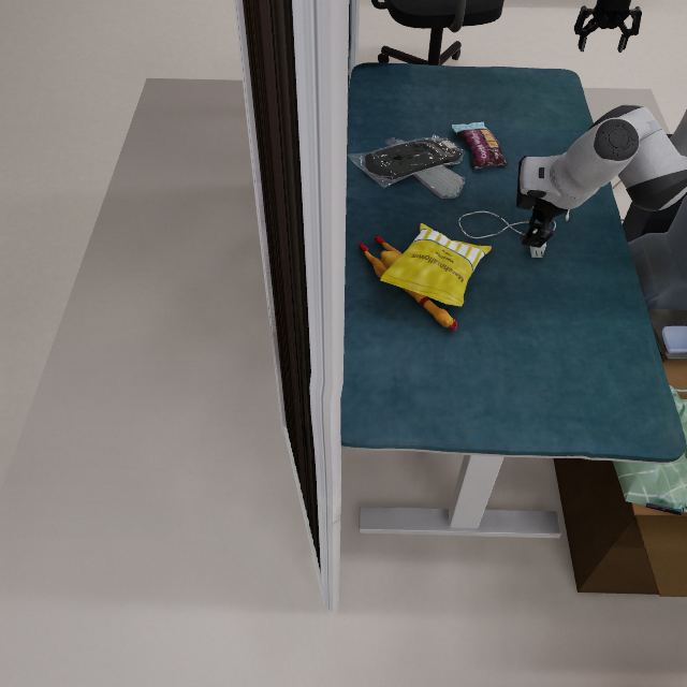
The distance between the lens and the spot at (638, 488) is 1.6 meters.
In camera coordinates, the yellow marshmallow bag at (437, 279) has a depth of 1.6 meters.
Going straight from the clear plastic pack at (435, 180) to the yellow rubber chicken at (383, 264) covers 0.4 meters.
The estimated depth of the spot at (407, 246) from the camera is 1.8 meters.
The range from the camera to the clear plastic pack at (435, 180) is 1.9 meters.
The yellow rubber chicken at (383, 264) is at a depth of 1.7 meters.
